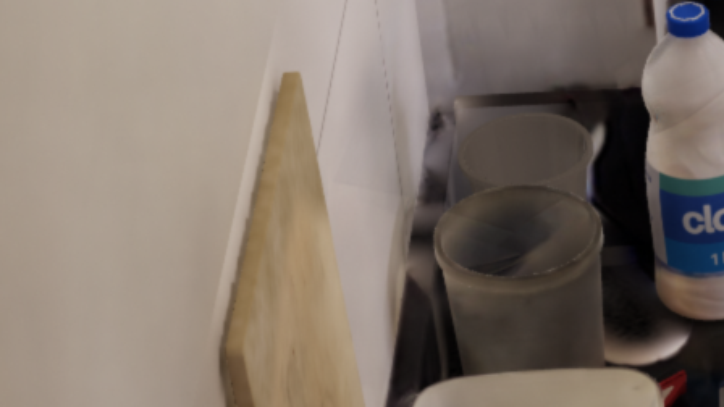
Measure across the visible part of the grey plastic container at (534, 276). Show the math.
Actual size: about 10.8 cm
Edges: (446, 282), (600, 273)
Apparent size = sqrt((600 - 446)^2 + (282 - 273)^2) = 154 px
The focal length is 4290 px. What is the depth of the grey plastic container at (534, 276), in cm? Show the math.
Depth = focal length * actual size / apparent size = 4290 * 10.8 / 154 = 300.9 cm
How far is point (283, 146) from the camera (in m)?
2.48
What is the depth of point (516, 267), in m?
3.08
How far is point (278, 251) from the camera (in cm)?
243.5
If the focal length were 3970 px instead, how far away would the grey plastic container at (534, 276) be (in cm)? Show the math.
Depth = focal length * actual size / apparent size = 3970 * 10.8 / 154 = 278.4 cm
